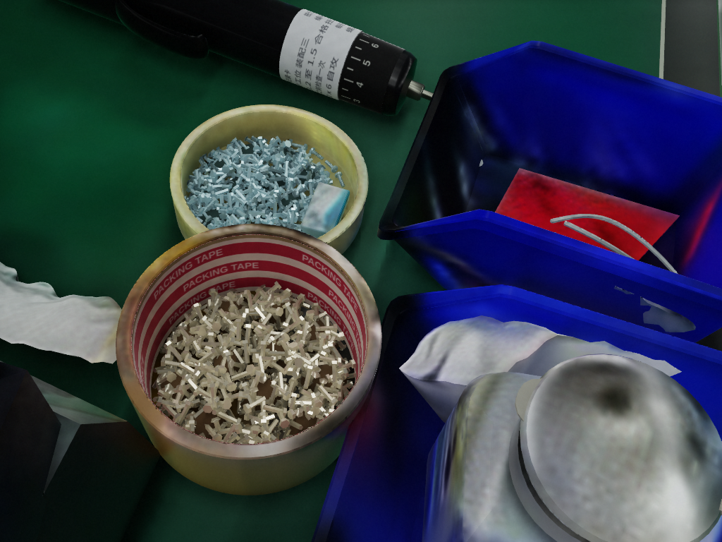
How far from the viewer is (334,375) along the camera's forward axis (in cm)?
24.0

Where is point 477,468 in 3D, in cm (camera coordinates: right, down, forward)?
(2.9, 5.0, 16.7)

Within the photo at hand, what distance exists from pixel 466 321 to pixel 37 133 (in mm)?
217

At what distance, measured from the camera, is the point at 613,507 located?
135 mm

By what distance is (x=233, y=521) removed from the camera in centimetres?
22.4

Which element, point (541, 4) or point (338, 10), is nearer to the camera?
point (338, 10)

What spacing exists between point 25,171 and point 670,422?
27.2 centimetres

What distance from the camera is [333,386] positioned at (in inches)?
9.37

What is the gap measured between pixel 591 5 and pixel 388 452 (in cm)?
31.5

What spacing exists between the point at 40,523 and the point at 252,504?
0.303ft

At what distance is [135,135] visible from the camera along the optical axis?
0.310 meters

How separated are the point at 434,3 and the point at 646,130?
0.160m

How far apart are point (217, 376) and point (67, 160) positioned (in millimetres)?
134

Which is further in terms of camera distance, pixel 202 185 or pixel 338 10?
pixel 338 10

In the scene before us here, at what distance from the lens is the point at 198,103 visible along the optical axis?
12.78 inches

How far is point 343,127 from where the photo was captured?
0.327 meters

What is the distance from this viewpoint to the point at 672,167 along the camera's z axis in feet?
0.977

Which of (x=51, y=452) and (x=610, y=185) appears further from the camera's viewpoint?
(x=610, y=185)

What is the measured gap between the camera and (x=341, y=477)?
0.204m

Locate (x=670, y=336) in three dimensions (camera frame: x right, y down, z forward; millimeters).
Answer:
(97, 21, 207)

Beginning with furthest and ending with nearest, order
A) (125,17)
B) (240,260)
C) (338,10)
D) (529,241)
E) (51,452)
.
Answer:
(338,10) > (125,17) > (240,260) > (529,241) > (51,452)

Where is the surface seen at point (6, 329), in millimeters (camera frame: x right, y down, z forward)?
(-119, 20, 222)

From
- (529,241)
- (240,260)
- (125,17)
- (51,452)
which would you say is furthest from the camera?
(125,17)
